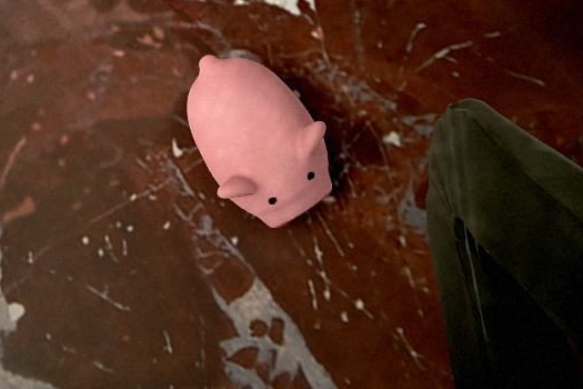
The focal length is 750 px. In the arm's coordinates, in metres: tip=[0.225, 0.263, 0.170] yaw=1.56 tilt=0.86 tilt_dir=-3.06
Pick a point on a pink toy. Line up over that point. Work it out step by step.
Pink toy: at (265, 159)
Going straight down, the gripper lands at: (233, 192)
Gap right in the image ≈ 0.008 m
Gap up in the image ≈ 0.008 m
Image right, in the arm's axes = (cos(yaw), sin(yaw)) = (cos(1.56), sin(1.56)) = (0.011, 1.000)
Image up, in the arm's axes = (-sin(yaw), cos(yaw)) = (-1.000, 0.011)
Move = gap right × image right + gap up × image up = 0.008 × (0.011, 1.000) + 0.008 × (-1.000, 0.011) = (-0.008, 0.008) m
New position = tip + move = (0.225, 0.263) + (-0.008, 0.008) = (0.217, 0.271) m
Length of the move = √((-0.008)² + 0.008²) = 0.011 m
Lined up already (within 0.02 m)? 0.011 < 0.02, so yes
